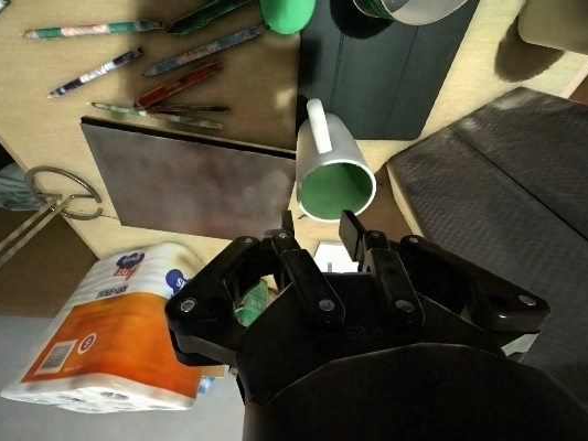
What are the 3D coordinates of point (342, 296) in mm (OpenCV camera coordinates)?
(18, 29, 89)

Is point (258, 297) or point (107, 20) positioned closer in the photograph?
point (107, 20)

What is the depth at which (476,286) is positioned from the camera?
0.318ft

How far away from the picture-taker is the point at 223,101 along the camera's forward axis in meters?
0.337

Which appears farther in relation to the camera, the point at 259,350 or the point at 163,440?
the point at 163,440

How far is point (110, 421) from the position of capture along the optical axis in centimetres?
56.4

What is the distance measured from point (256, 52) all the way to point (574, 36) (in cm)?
32.3

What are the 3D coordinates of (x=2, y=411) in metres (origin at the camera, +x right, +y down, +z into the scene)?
(-0.772, 0.506, 0.551)

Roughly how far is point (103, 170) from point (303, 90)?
36.5 cm

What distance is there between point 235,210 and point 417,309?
1.347 feet

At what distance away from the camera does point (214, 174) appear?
0.396 metres

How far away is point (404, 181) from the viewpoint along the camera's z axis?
1.153 feet

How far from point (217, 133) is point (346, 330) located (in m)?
0.372

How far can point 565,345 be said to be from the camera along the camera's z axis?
0.169 metres

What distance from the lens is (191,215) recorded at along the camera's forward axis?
1.507 feet

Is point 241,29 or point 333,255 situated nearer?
point 241,29

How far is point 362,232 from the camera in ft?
0.459
